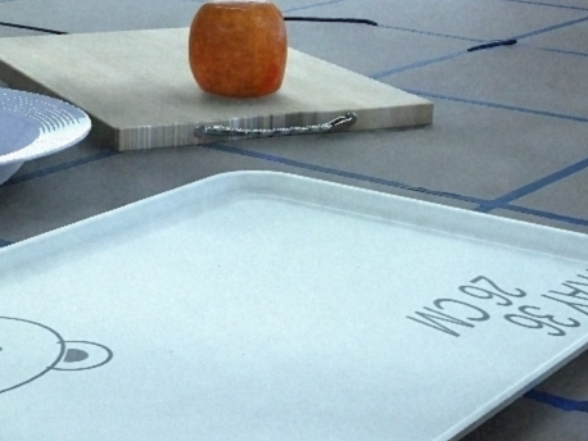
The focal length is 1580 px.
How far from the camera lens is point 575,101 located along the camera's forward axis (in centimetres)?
120.7

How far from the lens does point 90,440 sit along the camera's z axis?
1.916ft

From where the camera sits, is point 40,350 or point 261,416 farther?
point 40,350

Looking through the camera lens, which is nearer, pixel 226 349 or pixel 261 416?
pixel 261 416

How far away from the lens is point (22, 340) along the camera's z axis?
0.677 metres

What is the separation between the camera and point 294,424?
1.992 ft

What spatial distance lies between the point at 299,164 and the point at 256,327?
0.301m

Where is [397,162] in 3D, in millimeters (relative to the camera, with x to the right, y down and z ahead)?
(65, -37, 1011)

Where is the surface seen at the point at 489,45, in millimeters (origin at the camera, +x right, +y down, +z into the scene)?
(172, -155, 1408)

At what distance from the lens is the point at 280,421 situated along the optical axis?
2.001 ft

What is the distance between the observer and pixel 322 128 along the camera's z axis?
41.30 inches

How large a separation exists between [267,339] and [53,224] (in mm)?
204

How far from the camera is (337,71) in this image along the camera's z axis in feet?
3.946

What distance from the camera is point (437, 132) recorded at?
1093 millimetres

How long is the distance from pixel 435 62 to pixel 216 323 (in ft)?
2.212

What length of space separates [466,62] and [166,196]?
543 mm
